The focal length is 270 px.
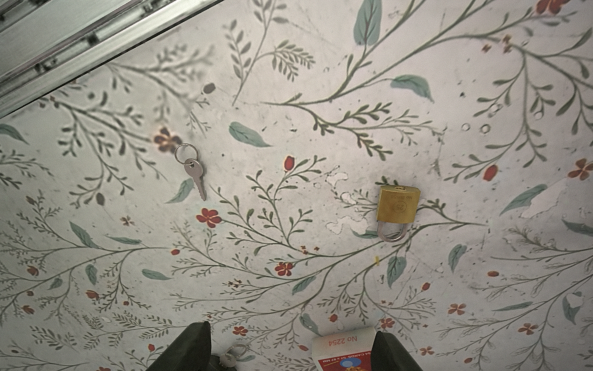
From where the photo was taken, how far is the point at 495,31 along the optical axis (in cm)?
14.6

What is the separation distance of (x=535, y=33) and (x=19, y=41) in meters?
0.306

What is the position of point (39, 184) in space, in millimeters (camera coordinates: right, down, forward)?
(-202, -1, 211)

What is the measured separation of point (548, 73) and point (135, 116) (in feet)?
0.836

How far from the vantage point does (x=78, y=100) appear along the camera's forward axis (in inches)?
7.18

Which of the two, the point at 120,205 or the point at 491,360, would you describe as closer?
the point at 120,205

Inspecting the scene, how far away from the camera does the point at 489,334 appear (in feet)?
0.755

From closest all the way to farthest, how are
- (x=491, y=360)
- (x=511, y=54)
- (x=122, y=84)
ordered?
(x=511, y=54), (x=122, y=84), (x=491, y=360)

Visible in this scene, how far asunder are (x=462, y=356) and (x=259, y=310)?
18.8cm

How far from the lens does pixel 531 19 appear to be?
14.3 centimetres

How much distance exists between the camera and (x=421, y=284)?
216 mm

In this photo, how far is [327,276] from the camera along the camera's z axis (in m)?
0.221

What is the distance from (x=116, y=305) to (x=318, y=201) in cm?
22.3

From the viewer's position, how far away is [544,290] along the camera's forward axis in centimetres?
20.8

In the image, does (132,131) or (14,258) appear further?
(14,258)

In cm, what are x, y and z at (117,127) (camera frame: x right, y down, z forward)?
(-12.5, -4.0, 18.7)

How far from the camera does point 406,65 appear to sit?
0.157 meters
